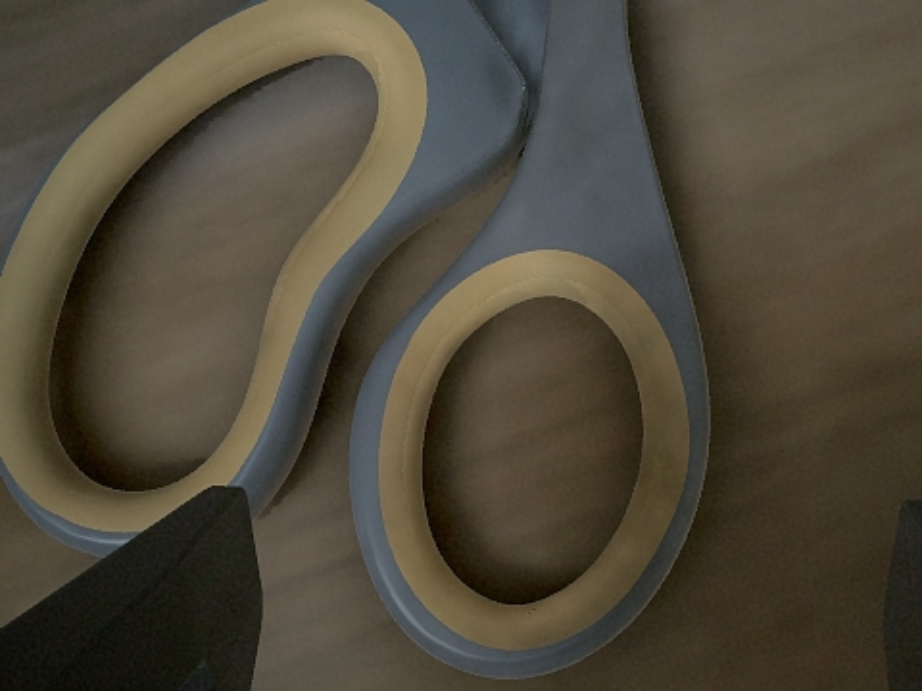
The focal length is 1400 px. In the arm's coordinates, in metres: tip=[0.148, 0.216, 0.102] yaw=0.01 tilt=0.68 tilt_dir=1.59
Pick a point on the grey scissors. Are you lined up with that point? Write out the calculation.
Grey scissors: at (538, 231)
Going straight down, the gripper lands at: (585, 530)
Error right in the image ≈ -0.006 m
Error up in the image ≈ 0.035 m
Image right, in the arm's axes = (cos(yaw), sin(yaw)) = (cos(0.01), sin(0.01)) = (1.000, 0.010)
Image up, in the arm's axes = (-sin(yaw), cos(yaw)) = (-0.010, 1.000)
Move = error right × image right + error up × image up = -0.006 × (1.000, 0.010) + 0.035 × (-0.010, 1.000) = (-0.006, 0.035) m
Target = tip + move = (0.148, 0.216) + (-0.006, 0.035) = (0.142, 0.251) m
Length of the move = √((-0.006)² + 0.035²) = 0.036 m
Lined up (within 0.02 m)? 0.036 ≥ 0.02, so no
